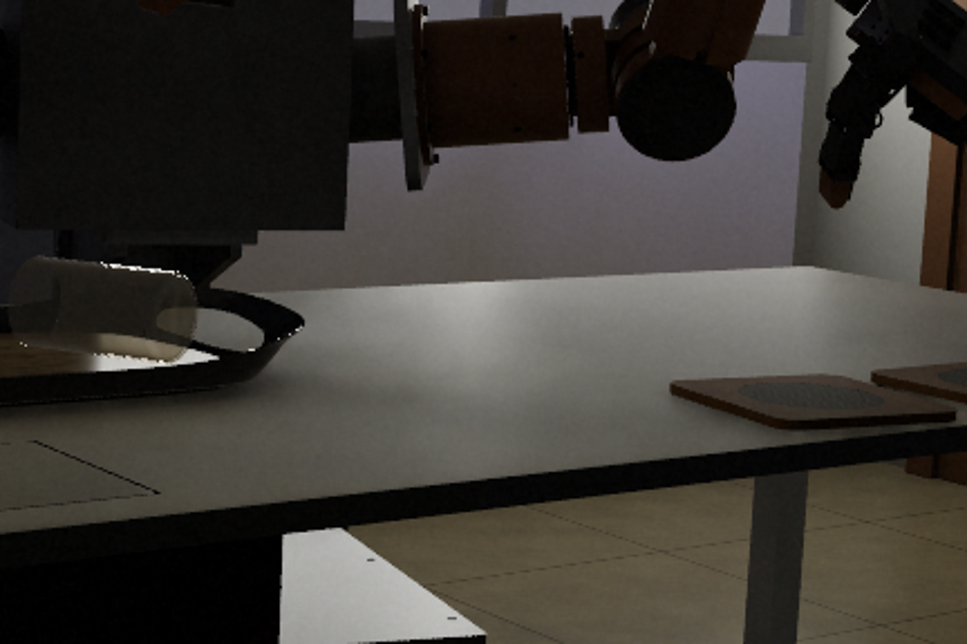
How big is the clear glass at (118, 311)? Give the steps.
Real span ≈ 13.3 cm
Opposite edges: (9, 299), (196, 321)
Apparent span = √((196 − 9)² + (321 − 299)²) = 188 px
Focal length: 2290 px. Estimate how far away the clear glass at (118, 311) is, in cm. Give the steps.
Depth = focal length × real span / apparent span = 2290 × 13.3 / 188 = 162.0 cm
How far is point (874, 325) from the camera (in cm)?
200.4
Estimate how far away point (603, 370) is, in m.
1.698
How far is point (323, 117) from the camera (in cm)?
229.7
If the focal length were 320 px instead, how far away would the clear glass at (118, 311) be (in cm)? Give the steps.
Depth = focal length × real span / apparent span = 320 × 13.3 / 188 = 22.6 cm
